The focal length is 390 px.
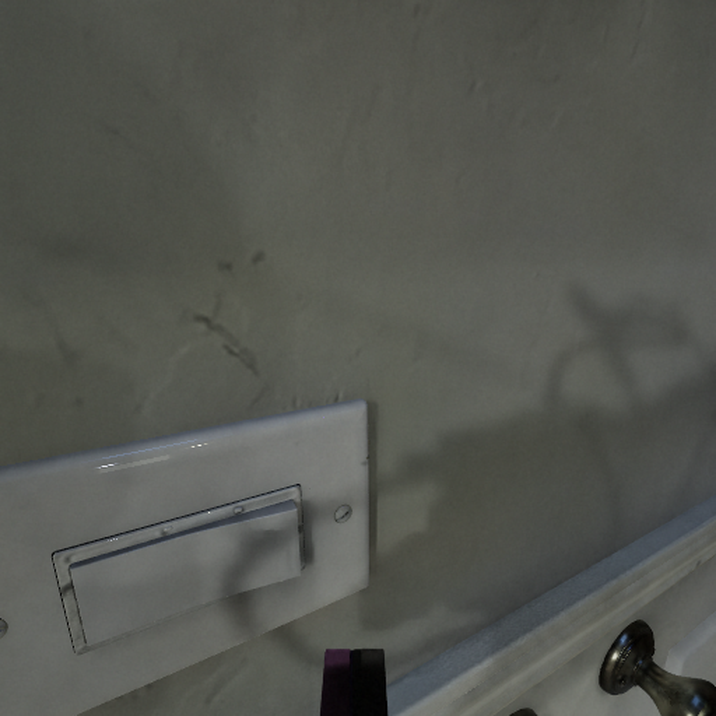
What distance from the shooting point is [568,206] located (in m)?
0.17

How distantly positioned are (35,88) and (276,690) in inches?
8.10

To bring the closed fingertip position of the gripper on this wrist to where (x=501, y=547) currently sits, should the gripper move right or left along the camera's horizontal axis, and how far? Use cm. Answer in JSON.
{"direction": "right", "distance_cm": 7.5}

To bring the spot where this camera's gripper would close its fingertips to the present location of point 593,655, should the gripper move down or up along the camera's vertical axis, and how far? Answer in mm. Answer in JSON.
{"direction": "down", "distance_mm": 162}

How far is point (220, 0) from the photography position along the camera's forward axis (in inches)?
3.84

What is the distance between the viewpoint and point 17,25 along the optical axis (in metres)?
0.08

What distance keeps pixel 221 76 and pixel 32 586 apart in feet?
0.46

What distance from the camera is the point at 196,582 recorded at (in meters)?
0.12

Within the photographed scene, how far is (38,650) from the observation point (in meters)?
0.10

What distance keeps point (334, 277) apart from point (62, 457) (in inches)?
3.57

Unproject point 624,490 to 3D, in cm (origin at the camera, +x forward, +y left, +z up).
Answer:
(25.0, -17.2, -8.5)

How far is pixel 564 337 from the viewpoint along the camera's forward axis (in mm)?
188

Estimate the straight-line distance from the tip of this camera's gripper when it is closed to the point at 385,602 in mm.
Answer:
95

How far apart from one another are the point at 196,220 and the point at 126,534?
88 millimetres

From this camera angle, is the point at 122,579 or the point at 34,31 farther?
the point at 122,579

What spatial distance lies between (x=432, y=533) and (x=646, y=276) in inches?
6.98

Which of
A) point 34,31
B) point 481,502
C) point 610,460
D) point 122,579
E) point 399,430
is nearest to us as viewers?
point 34,31

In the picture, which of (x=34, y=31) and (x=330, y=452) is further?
(x=330, y=452)

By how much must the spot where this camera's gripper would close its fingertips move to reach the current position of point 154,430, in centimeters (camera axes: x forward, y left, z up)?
(2.7, 5.8, 4.9)

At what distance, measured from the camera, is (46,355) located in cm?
9.6

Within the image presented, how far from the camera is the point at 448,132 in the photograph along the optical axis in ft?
0.44

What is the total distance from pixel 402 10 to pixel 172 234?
98 mm

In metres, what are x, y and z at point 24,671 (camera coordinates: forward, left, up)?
(0.102, 0.088, -0.083)

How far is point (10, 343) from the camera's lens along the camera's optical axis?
0.09 m

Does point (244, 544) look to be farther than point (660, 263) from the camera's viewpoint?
No

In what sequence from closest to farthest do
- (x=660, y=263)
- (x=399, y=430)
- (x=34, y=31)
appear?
(x=34, y=31), (x=399, y=430), (x=660, y=263)

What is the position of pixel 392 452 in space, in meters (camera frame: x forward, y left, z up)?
(0.154, -0.014, -0.037)
